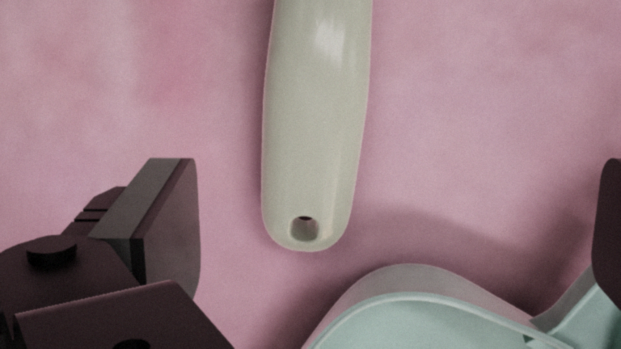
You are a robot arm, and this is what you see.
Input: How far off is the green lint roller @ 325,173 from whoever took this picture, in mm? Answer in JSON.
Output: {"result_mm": 210}
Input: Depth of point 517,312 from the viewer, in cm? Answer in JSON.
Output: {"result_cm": 23.4}
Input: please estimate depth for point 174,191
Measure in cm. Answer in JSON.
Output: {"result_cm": 10.0}
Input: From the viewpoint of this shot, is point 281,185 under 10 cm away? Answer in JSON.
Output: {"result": false}
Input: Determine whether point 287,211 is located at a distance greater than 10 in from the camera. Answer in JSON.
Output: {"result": false}
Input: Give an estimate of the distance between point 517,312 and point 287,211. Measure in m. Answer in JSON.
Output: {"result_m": 0.082}
